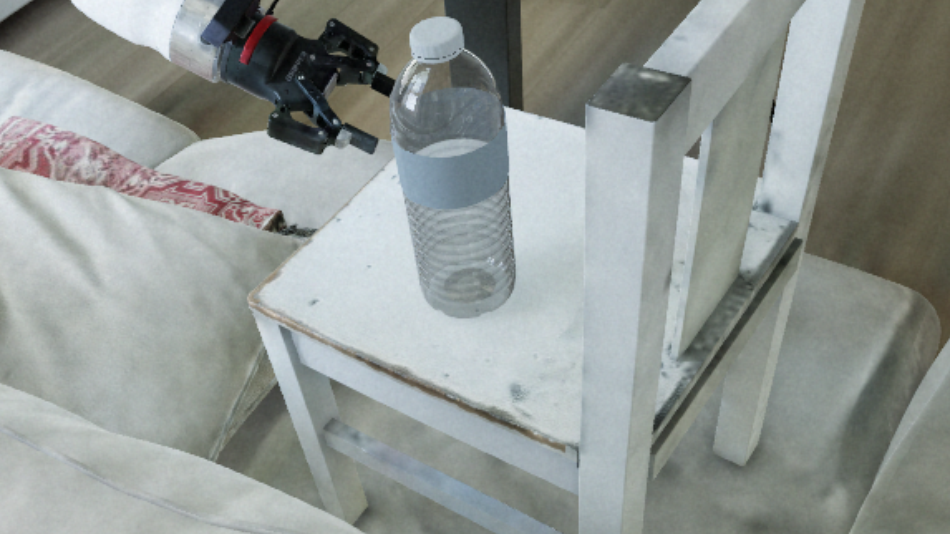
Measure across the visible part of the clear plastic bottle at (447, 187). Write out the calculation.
Real span ~ 6.2 cm
Edge pixels: (403, 196), (508, 175)
Span in the image = sqrt((508 - 403)**2 + (196 - 175)**2) = 107 px
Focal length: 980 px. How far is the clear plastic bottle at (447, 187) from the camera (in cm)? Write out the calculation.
Distance from the camera = focal length * real span / span in the image = 980 * 6.2 / 107 = 56.8 cm
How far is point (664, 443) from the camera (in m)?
0.569
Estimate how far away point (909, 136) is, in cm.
168.1
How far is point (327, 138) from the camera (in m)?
0.949
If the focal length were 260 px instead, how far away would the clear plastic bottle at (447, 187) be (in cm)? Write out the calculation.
Distance from the camera = focal length * real span / span in the image = 260 * 6.2 / 107 = 15.1 cm
